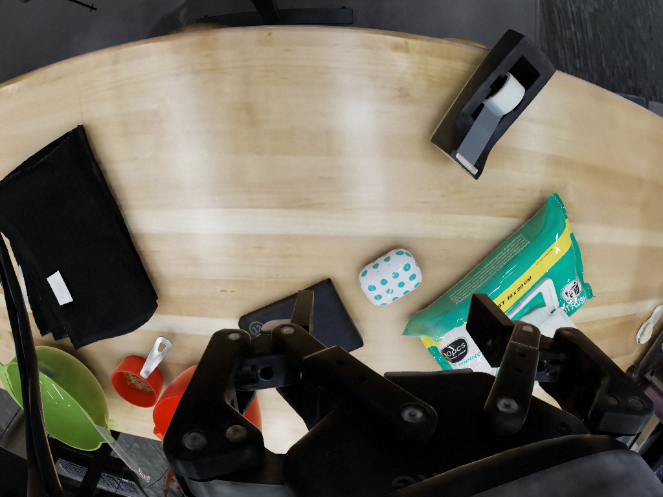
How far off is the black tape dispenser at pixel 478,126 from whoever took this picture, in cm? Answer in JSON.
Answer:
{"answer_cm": 24.2}
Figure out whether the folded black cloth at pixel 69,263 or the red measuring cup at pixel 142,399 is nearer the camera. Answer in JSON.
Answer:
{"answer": "folded black cloth"}
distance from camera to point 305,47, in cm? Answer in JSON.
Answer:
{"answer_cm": 26.3}
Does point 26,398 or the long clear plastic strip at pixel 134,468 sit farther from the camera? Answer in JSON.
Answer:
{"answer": "long clear plastic strip at pixel 134,468"}
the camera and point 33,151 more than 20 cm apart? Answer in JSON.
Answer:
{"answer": true}
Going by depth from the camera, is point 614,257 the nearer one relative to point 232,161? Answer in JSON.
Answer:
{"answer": false}
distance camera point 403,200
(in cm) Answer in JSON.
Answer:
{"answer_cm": 32.4}
